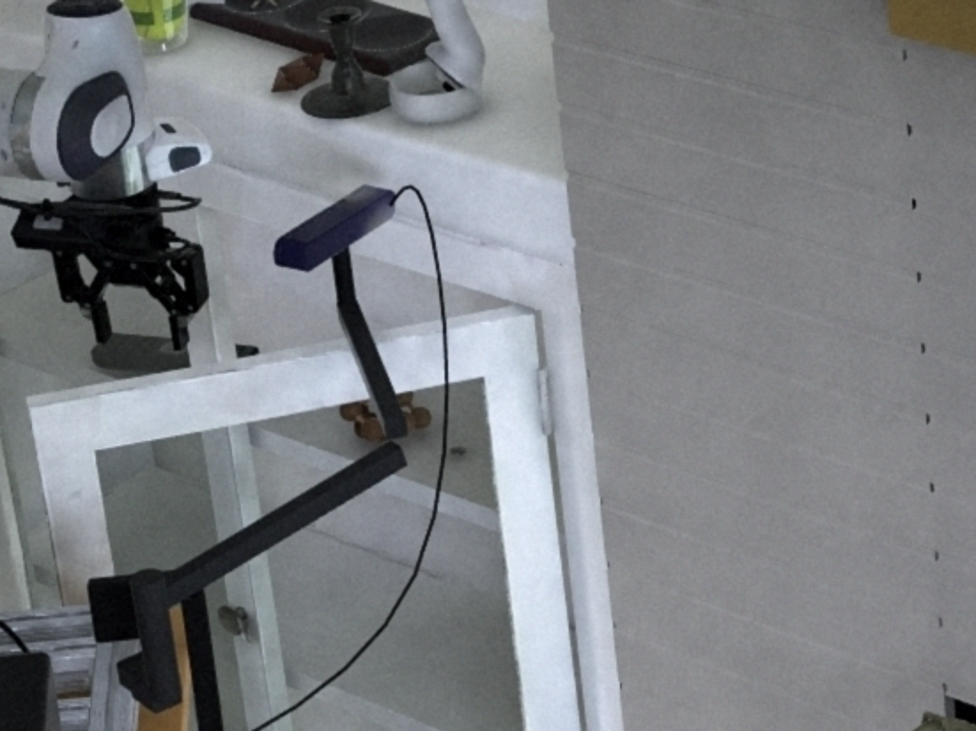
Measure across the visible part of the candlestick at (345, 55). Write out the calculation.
Real span ≈ 11.0 cm
Endpoints: (345, 7), (345, 118)
Span in the image = 118 - 7 = 111 px
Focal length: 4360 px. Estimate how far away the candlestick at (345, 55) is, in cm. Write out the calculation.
Depth = focal length × real span / span in the image = 4360 × 11.0 / 111 = 432.1 cm
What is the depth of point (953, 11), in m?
3.52
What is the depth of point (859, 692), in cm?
399.3
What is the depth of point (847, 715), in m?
4.02
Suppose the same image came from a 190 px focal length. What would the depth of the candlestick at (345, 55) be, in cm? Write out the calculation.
Depth = focal length × real span / span in the image = 190 × 11.0 / 111 = 18.8 cm
